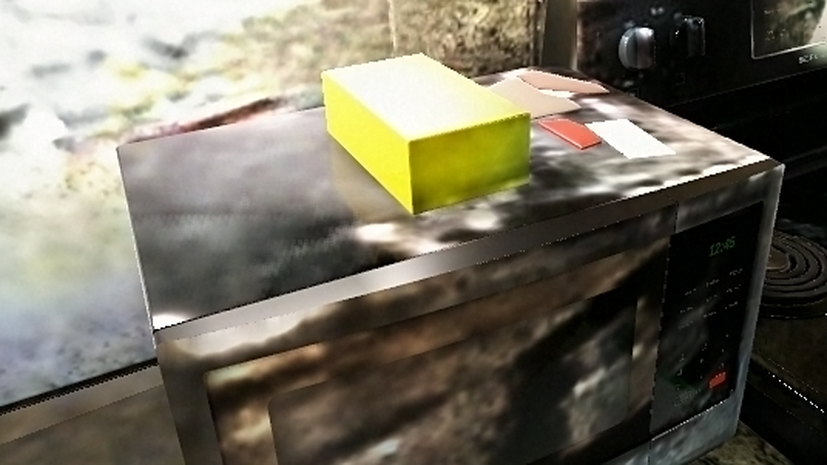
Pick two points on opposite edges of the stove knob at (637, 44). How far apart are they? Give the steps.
Actual span ≈ 4.5 cm
Edge pixels: (637, 28), (637, 69)
Span in pixels = 69 - 28 = 41 px
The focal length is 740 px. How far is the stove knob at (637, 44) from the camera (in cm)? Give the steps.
Distance = focal length * actual span / span in pixels = 740 * 4.5 / 41 = 81.2 cm
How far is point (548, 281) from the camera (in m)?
0.468
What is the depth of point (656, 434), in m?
0.588
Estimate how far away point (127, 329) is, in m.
0.792
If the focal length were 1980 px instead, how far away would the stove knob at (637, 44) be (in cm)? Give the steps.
Distance = focal length * actual span / span in pixels = 1980 * 4.5 / 41 = 217.3 cm
